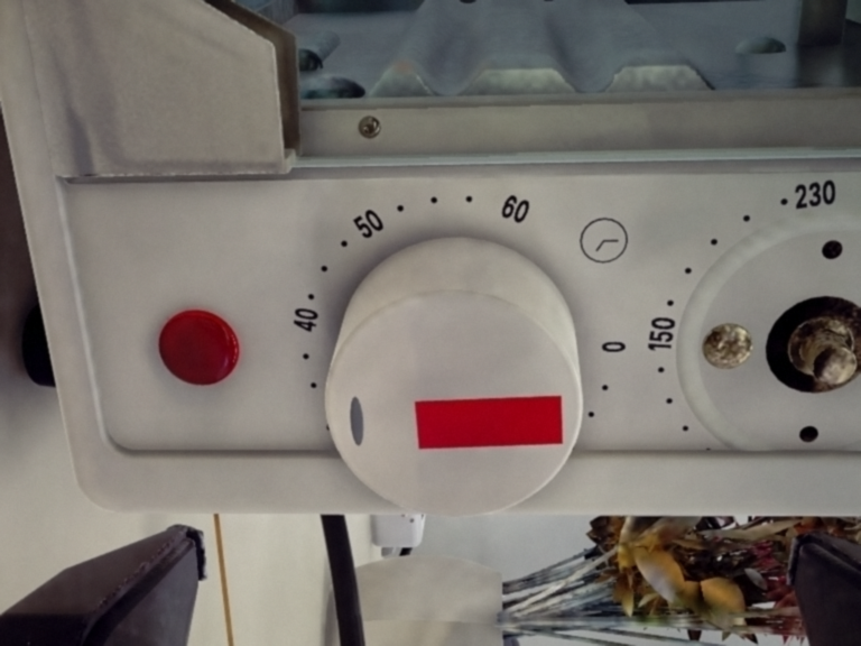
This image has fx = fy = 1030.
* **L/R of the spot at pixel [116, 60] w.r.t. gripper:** left
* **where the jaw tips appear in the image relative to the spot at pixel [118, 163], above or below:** below
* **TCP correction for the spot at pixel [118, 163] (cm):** left 4.9, then up 2.9
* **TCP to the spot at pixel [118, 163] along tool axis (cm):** 5.4
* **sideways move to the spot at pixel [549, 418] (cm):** right 1.0
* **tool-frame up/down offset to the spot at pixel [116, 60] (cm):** up 4.2
